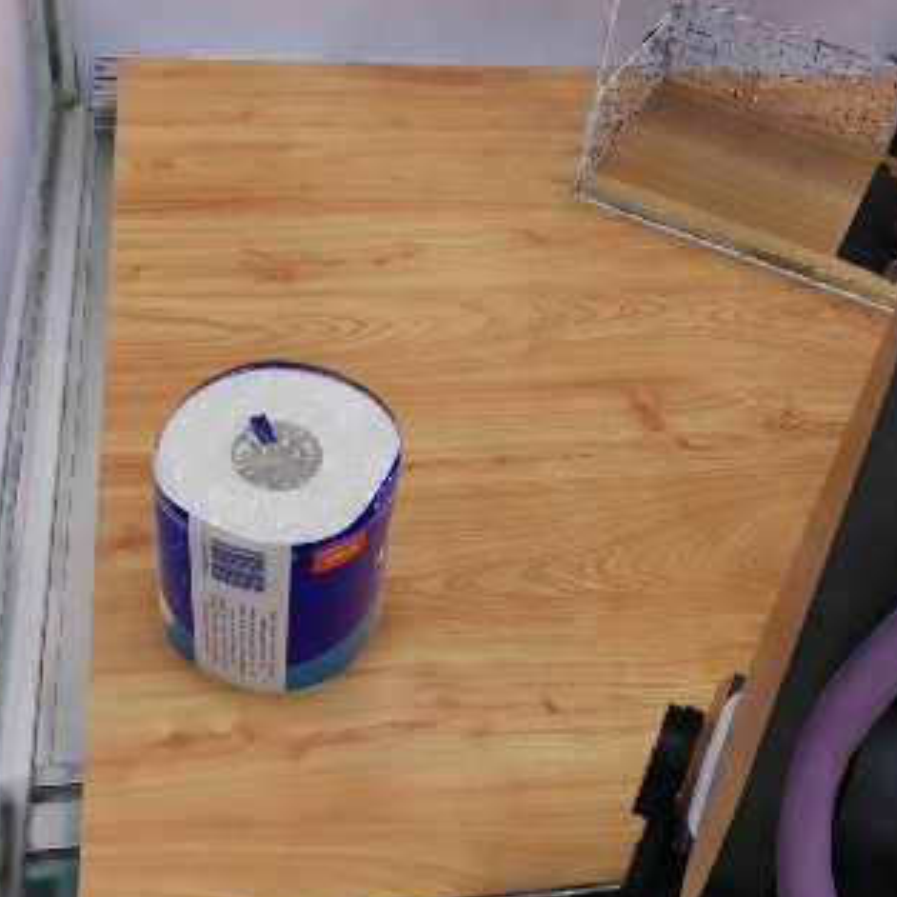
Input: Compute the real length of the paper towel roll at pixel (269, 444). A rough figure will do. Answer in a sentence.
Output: The length of the paper towel roll at pixel (269, 444) is about 15 cm.
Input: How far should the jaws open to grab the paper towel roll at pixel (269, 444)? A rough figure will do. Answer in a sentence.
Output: The width of the paper towel roll at pixel (269, 444) is 10 cm.
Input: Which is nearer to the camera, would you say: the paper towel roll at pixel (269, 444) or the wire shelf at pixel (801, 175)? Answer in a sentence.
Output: Between the paper towel roll at pixel (269, 444) and the wire shelf, the one that comes first in depth is the paper towel roll.
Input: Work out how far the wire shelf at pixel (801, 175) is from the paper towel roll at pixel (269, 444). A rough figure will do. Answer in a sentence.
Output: The wire shelf at pixel (801, 175) and the paper towel roll at pixel (269, 444) sit about 56 cm from each other.
